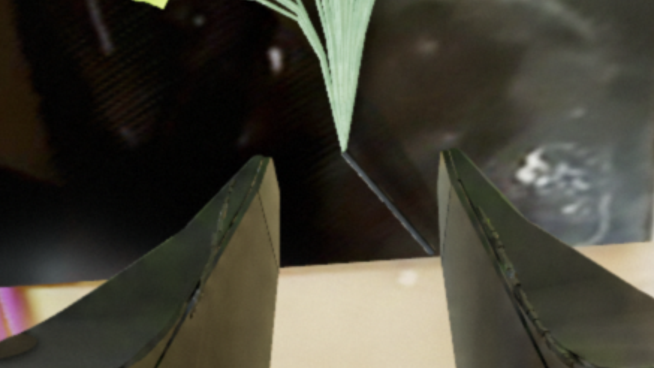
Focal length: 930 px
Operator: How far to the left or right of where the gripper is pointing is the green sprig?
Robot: Left 1 mm.
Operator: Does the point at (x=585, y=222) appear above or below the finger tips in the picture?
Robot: Below.
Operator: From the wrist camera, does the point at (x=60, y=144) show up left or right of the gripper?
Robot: Left.
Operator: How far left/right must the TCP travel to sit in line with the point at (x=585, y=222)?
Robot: Right 49 mm.
